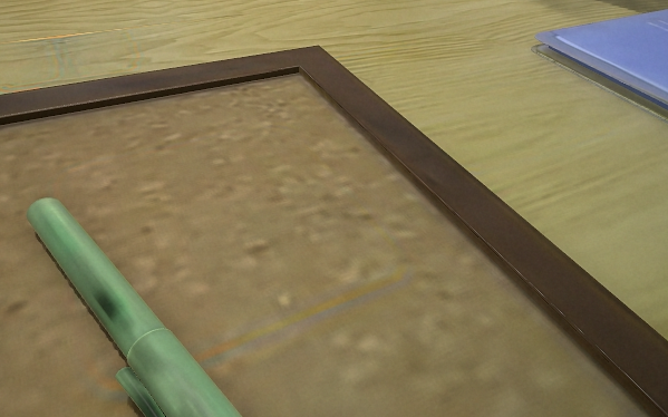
[INFO] sensor-to-light blue file folder at column 615, row 59 distance (cm): 36.2
[INFO] farthest of pixel column 94, row 191 and the green marker pen at column 116, row 294: pixel column 94, row 191
[INFO] measured distance the green marker pen at column 116, row 294 to pixel column 218, row 285 (cm): 3.4
[INFO] nearer item, pixel column 350, row 359 vs pixel column 137, row 86: pixel column 350, row 359
